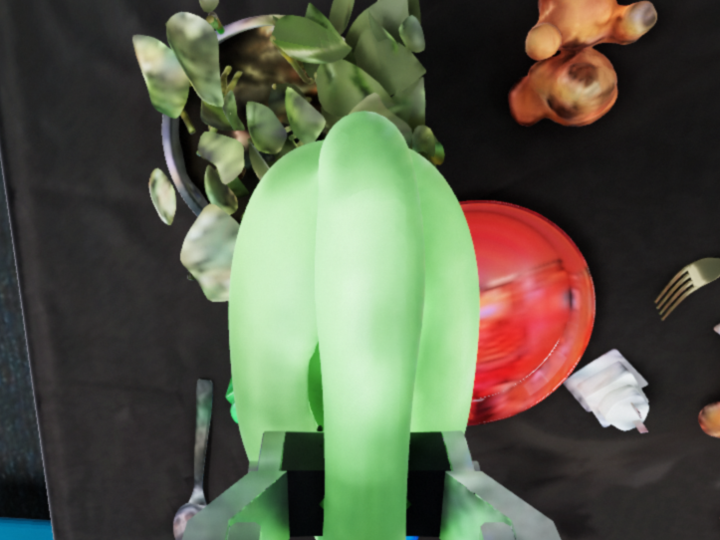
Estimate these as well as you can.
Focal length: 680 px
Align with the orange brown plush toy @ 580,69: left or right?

I'm going with right.

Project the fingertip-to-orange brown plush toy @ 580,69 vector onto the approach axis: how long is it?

Something like 337 millimetres.

